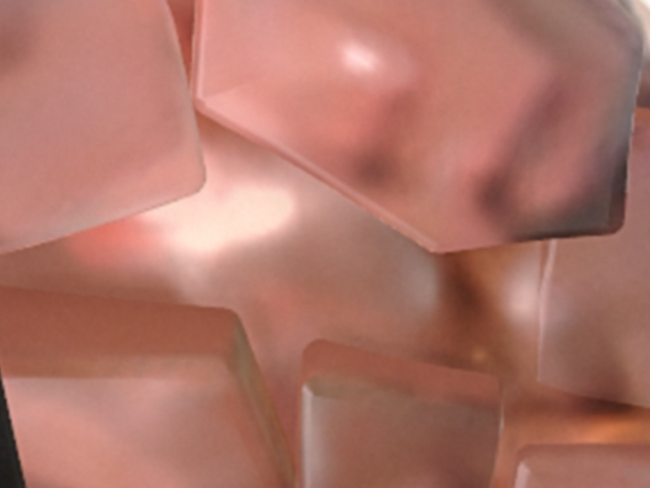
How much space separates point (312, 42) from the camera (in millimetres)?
101

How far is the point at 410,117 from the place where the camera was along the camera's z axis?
10.4 cm

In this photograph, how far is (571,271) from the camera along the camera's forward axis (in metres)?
0.120

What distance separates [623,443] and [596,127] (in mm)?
40

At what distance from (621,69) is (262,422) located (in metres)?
0.046

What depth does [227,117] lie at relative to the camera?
0.104 metres

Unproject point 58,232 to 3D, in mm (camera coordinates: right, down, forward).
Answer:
(-25, -1, 117)

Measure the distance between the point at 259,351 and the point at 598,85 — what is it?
42mm

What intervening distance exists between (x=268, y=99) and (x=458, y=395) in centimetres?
3.5

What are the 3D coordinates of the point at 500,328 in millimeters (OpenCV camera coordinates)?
(17, 8, 122)

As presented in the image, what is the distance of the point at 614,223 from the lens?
0.107 metres

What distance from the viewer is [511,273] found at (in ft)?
0.395

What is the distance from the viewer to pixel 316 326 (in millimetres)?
121

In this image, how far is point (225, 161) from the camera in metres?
0.117
